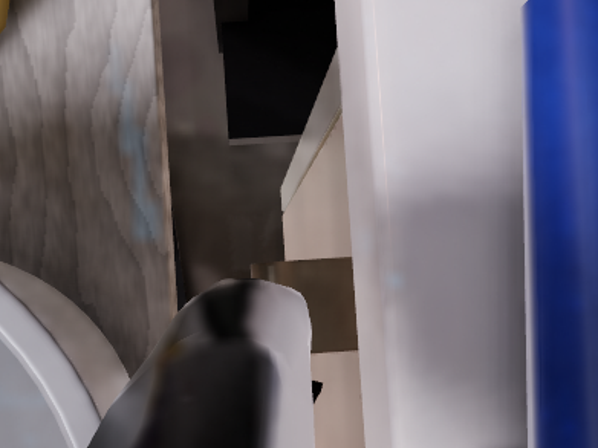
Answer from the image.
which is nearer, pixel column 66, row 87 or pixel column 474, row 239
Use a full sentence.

Of the two, pixel column 66, row 87 and pixel column 474, row 239, the one nearest the camera is pixel column 474, row 239.

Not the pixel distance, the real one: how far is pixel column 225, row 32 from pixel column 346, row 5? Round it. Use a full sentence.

The vector from pixel column 225, row 32 to pixel column 346, row 5 has a length of 72 centimeters.

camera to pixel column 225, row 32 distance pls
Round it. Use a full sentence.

Pixel column 225, row 32 sits 86 centimeters from the camera.

